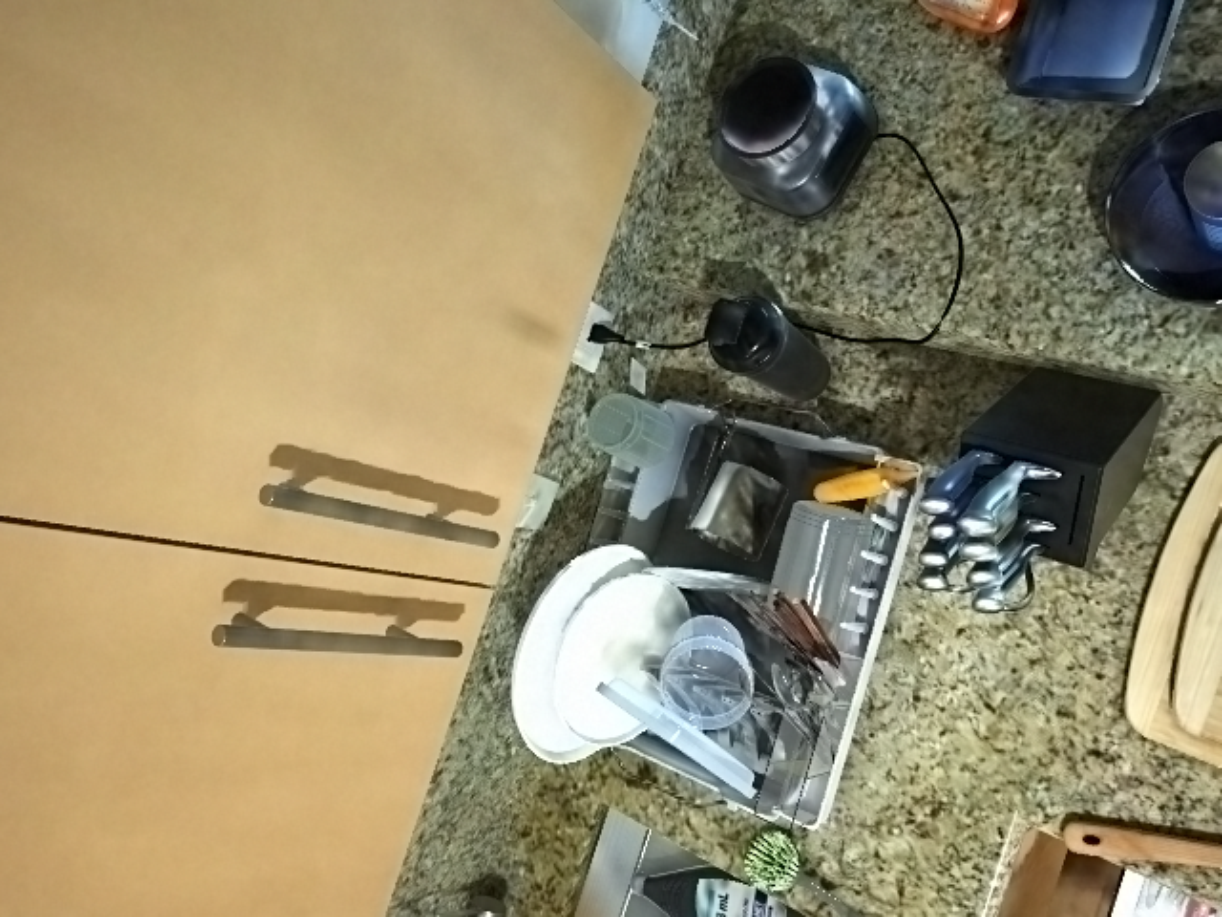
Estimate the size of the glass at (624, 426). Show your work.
True size ≈ 11.3 cm
Edges: (592, 410), (671, 450)
Apparent size = sqrt((671 - 592)^2 + (450 - 410)^2) = 89 px
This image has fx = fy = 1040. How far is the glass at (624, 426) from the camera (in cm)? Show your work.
Depth = focal length * true size / apparent size = 1040 * 11.3 / 89 = 132.0 cm
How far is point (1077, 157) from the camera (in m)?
1.084
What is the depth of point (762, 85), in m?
1.174
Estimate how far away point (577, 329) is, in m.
0.792
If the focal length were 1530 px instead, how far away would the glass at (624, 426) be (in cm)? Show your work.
Depth = focal length * true size / apparent size = 1530 * 11.3 / 89 = 194.3 cm
